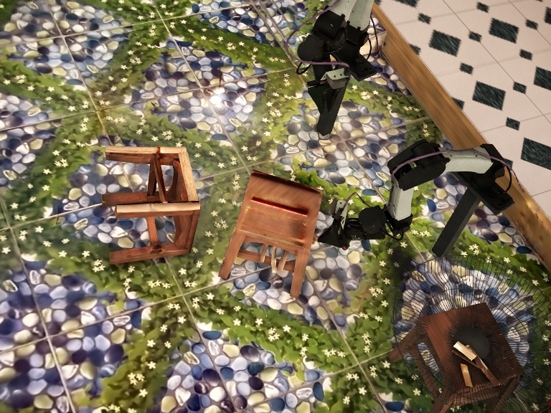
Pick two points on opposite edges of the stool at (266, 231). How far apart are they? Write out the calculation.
True size ≈ 22.1 cm
Edges: (236, 223), (311, 243)
Size in pixels = √((311 − 236)² + (243 − 223)²) = 78 px
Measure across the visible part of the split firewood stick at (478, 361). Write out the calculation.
True size ≈ 12.7 cm
Edges: (466, 345), (497, 385)
Size in pixels = √((497 − 466)² + (385 − 345)²) = 51 px
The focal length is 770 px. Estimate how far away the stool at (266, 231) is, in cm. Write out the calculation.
Distance from the camera = focal length × true size / size in pixels = 770 × 22.1 / 78 = 218.2 cm
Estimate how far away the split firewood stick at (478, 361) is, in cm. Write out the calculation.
Distance from the camera = focal length × true size / size in pixels = 770 × 12.7 / 51 = 191.7 cm
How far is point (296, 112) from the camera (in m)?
2.84
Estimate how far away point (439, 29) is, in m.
3.09
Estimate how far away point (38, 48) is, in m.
2.81
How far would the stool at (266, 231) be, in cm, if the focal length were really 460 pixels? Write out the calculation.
Distance from the camera = focal length × true size / size in pixels = 460 × 22.1 / 78 = 130.3 cm
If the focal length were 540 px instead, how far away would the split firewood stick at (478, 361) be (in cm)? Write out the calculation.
Distance from the camera = focal length × true size / size in pixels = 540 × 12.7 / 51 = 134.5 cm
